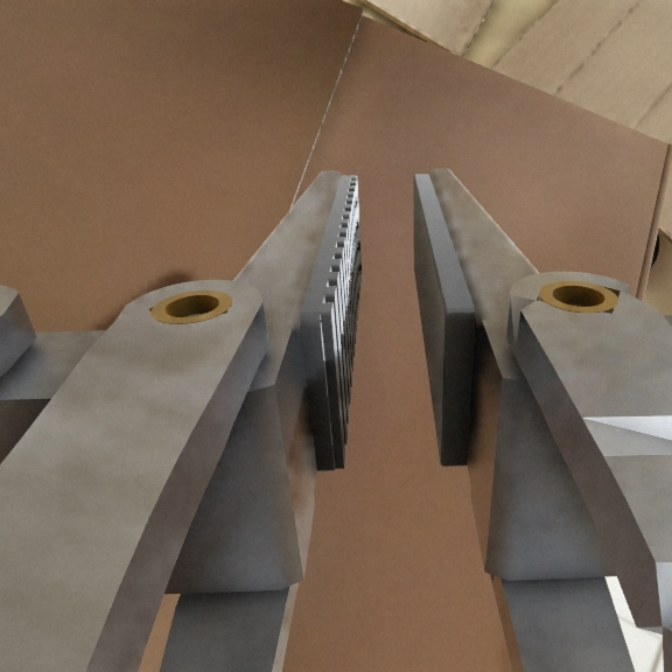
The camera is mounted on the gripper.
Query: Measure how far the spot at (105, 200) is from the gripper's fingertips.
A) 34 cm
B) 16 cm
C) 69 cm
D) 8 cm
Result: D
Query: My fingers vs the spot at (659, 148): how far apart, left to right?
A) right by 9 cm
B) left by 9 cm
Result: A
Query: Quick check: fingertips to the spot at (659, 148), along the approach axis, how far?
A) 15 cm
B) 8 cm
Result: B
Query: left or right of the jaws: the spot at (243, 172)
A) left
B) right
Result: A
Query: would 3.2 cm of forward travel leave the gripper short of the spot at (243, 172)
A) Yes
B) No
Result: A
